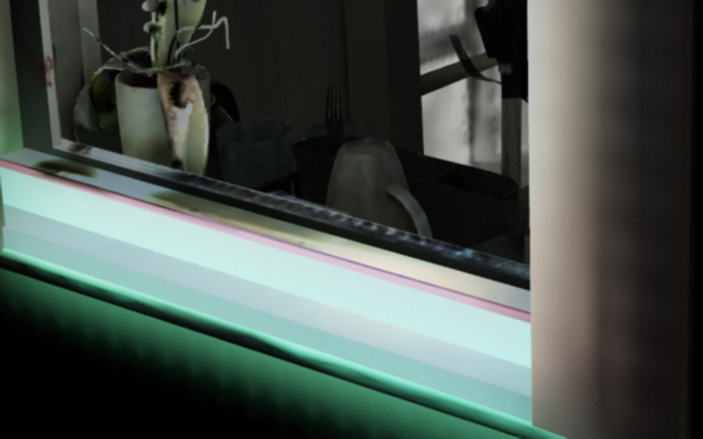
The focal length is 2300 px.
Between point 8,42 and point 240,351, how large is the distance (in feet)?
1.231

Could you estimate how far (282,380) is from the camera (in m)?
1.781

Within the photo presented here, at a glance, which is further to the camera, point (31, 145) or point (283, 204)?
point (31, 145)

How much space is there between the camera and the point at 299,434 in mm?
1783

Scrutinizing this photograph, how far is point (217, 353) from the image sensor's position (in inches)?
71.95

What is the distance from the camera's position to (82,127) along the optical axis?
2.079 metres

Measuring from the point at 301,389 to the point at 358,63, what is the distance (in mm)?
2685

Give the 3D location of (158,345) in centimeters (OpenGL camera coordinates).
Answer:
(-15.7, -10.3, -187.8)

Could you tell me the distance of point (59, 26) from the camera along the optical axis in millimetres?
2054

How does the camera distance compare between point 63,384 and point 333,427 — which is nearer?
point 333,427

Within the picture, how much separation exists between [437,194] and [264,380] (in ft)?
2.029

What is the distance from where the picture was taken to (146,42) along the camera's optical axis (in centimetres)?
403.0

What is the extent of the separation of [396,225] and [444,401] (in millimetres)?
725

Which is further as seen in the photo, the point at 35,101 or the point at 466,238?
the point at 466,238

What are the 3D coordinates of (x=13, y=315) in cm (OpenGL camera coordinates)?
(-29.6, -8.4, -201.0)

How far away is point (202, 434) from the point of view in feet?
6.127

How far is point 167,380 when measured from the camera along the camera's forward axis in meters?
1.881

